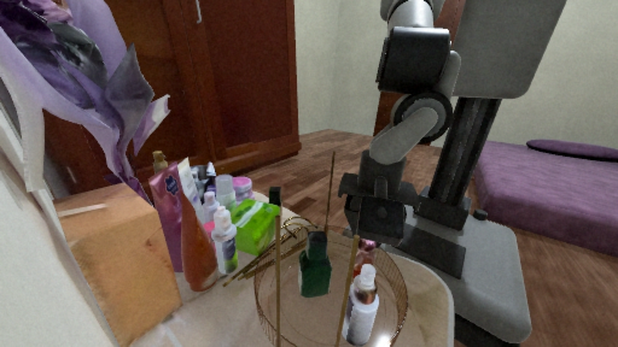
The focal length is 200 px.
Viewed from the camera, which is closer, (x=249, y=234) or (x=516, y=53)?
(x=249, y=234)

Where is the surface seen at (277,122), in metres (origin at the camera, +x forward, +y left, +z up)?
(1.596, 0.255, 0.409)

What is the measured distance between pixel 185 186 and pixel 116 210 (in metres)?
0.15

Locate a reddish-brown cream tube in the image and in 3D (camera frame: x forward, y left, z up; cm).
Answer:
(193,239), at (29.6, 17.0, -9.7)

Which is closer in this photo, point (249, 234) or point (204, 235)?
point (204, 235)

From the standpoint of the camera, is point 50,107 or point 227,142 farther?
point 227,142

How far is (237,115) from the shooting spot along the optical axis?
1.31m

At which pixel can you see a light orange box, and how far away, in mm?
[106,221], 232 mm

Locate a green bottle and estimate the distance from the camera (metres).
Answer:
[318,286], 0.315 metres

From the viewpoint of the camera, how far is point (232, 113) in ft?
4.21

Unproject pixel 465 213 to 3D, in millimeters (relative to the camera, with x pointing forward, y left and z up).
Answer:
(664, -519, -134)

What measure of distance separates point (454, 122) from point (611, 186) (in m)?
1.50

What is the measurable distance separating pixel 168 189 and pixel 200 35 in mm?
1077

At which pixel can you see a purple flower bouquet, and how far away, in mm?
(40, 60), 180 mm

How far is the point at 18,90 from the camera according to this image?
13.8 centimetres

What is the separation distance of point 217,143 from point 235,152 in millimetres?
139

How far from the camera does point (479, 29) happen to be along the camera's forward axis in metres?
0.46

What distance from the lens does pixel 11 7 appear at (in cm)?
17.2

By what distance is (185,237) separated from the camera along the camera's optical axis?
307 millimetres

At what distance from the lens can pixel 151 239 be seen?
0.848 feet

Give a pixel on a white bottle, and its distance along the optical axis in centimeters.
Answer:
(220, 240), 34.7 centimeters

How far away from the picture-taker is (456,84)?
507 mm
